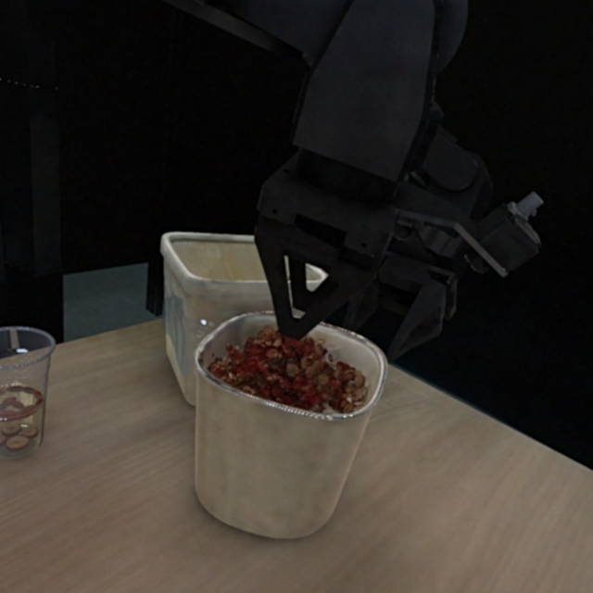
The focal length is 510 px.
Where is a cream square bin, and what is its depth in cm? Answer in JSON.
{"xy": [208, 303], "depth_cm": 48.7}
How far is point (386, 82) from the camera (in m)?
0.216
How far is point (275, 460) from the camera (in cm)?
36.9
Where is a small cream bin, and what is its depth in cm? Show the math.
Pixel: (245, 441)
Endpoints: (195, 443), (345, 479)
Apparent size = sqrt((345 - 195)**2 + (479 - 443)**2) = 154 px
Real size ~ 12.0 cm
Depth = focal length * real size / apparent size = 510 * 12.0 / 154 = 39.7 cm
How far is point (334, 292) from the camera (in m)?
0.279
